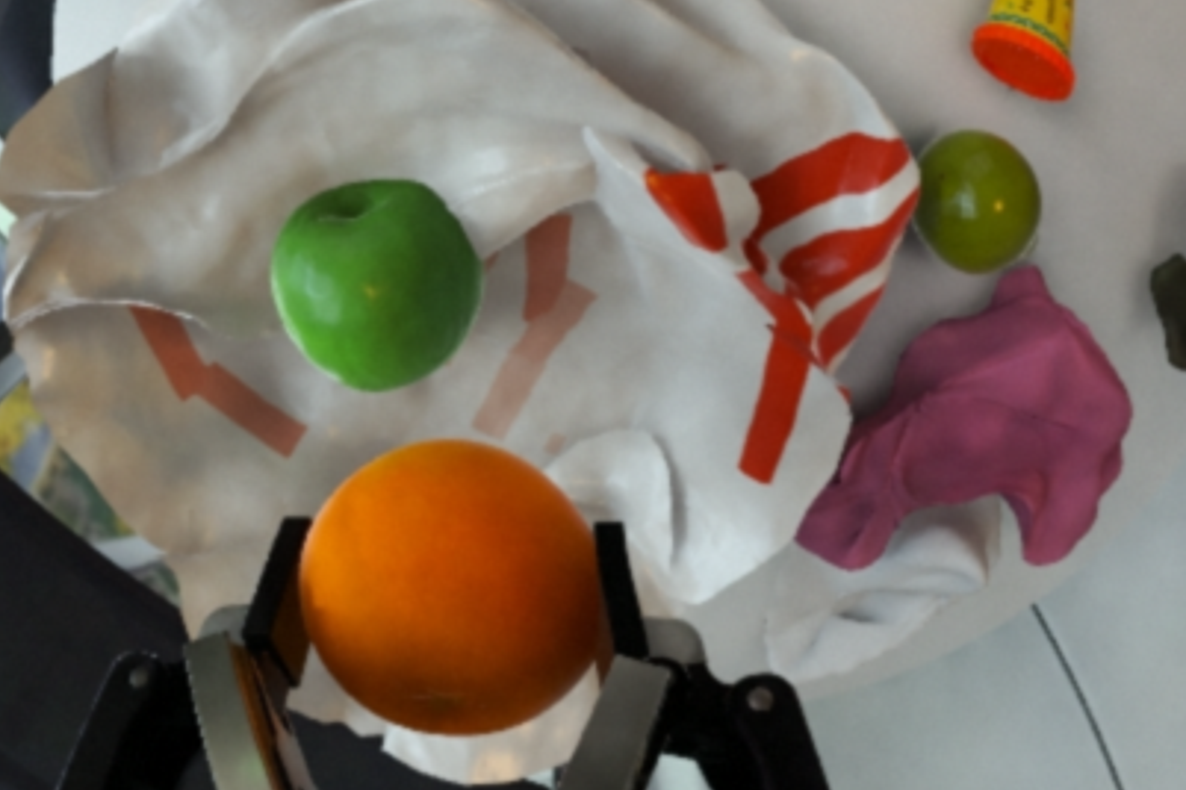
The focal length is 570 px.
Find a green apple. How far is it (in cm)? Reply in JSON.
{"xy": [405, 269], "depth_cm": 17.0}
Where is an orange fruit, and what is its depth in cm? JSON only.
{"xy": [408, 573], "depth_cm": 10.3}
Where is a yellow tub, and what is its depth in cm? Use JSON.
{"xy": [1028, 13], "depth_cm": 12.5}
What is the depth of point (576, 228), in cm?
21.4
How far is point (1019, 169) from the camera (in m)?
0.151
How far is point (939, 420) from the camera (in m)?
0.250
